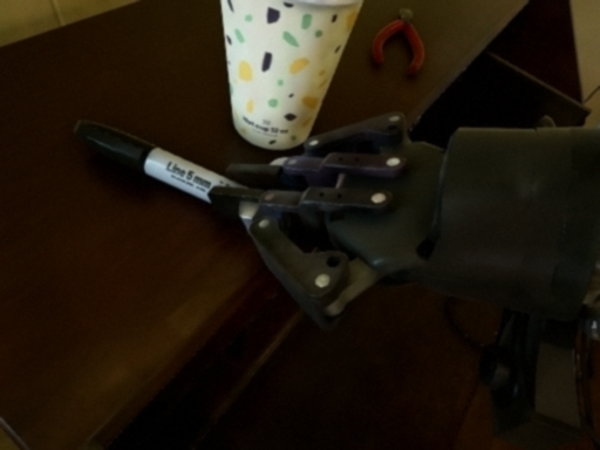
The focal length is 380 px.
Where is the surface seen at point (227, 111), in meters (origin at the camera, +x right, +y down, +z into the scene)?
(-0.055, -0.087, 0.290)

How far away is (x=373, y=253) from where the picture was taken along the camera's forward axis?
0.15 metres

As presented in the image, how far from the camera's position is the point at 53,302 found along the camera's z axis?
188mm

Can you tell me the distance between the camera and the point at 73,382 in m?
0.17

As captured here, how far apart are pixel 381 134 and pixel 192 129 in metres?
0.14

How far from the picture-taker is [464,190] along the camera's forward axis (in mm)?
135

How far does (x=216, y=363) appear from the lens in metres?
0.42

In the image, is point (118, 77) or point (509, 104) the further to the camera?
point (509, 104)

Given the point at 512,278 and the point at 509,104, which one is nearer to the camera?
the point at 512,278

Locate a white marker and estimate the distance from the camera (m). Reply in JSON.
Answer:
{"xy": [165, 163], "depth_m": 0.224}

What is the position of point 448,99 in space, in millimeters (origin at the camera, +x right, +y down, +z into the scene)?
(213, -181, 542)

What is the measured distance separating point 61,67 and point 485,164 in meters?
0.30

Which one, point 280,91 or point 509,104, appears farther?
point 509,104

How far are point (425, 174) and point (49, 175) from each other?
0.714 feet

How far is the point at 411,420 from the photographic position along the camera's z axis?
429 mm

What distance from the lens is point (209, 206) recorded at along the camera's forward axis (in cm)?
23.7

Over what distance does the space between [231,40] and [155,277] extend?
0.459 ft

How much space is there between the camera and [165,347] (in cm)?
18.6
